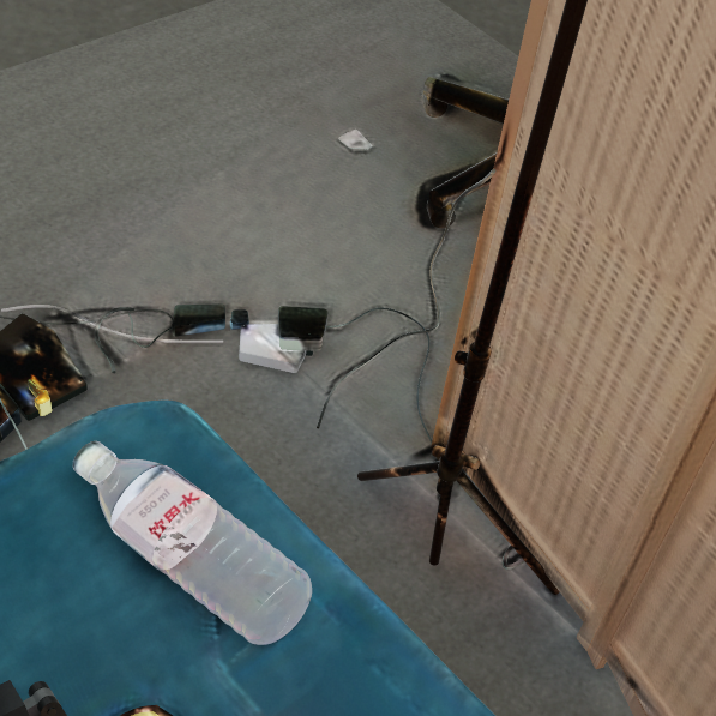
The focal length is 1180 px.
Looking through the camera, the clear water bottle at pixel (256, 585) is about 0.91 m away.
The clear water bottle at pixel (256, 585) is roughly 0.07 m across.
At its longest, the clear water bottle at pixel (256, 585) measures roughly 0.22 m.
